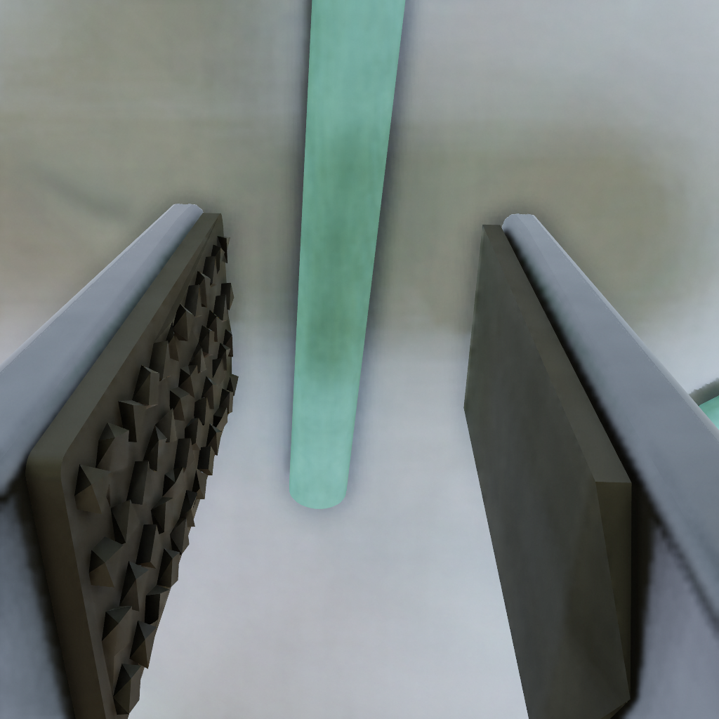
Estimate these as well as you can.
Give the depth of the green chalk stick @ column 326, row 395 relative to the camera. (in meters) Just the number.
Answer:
0.11
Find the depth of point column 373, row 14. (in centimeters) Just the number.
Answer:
8
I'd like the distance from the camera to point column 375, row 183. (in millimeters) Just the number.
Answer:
93
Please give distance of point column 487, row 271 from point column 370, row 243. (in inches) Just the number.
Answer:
1
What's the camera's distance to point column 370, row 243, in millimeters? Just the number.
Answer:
97
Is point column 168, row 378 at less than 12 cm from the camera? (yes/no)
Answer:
yes
